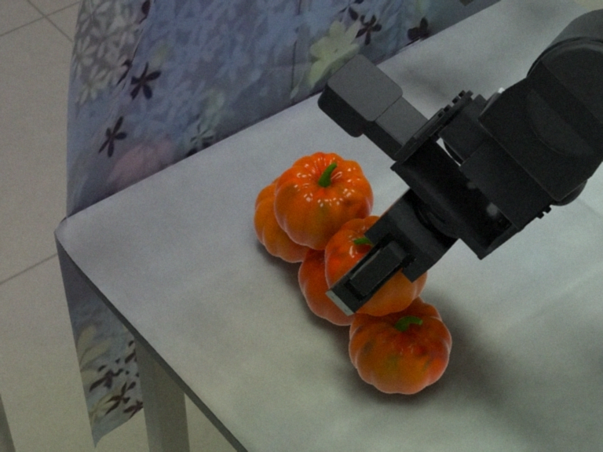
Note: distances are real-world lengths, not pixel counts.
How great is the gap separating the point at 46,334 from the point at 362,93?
4.149ft

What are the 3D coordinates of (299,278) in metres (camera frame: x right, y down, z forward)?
(-0.002, 0.047, 1.137)

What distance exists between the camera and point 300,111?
1.35m

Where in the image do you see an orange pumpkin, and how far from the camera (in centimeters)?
[403,342], 106.0 centimeters

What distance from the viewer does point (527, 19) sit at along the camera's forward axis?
1465mm

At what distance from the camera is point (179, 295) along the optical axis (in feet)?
3.84

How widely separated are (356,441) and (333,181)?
0.22 metres

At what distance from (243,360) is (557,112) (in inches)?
16.65

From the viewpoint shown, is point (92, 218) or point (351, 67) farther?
point (92, 218)

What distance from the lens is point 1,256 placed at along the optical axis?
7.251 feet

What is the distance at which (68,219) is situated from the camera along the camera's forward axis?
1.24 m

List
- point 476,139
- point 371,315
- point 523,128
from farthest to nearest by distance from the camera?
1. point 371,315
2. point 476,139
3. point 523,128

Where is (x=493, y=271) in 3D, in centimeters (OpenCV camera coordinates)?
(17.8, 4.2, 119.5)

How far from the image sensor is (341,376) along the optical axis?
110.8 cm

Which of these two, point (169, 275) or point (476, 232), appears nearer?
point (476, 232)

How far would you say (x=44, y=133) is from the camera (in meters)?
2.43

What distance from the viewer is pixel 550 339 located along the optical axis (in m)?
1.14

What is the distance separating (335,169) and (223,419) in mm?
234
